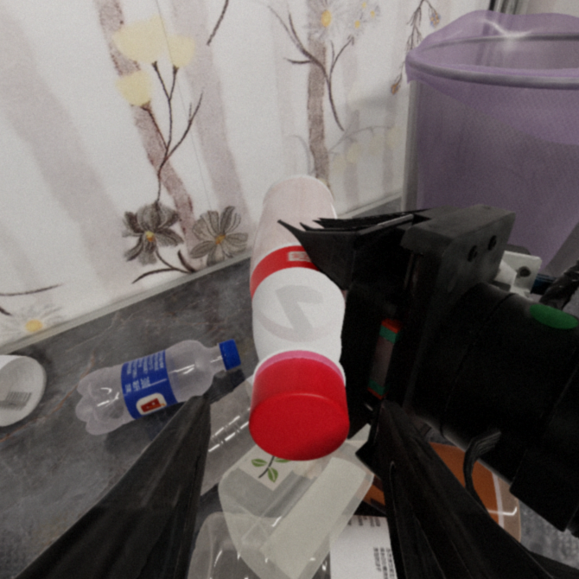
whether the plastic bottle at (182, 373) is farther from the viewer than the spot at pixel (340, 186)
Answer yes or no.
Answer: no
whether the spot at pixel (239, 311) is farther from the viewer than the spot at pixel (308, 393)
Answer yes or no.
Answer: yes
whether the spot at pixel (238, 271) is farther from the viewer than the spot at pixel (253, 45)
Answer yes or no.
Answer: yes
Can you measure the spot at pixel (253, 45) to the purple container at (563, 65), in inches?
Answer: 15.0 inches
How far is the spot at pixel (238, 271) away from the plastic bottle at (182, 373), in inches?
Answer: 8.4 inches
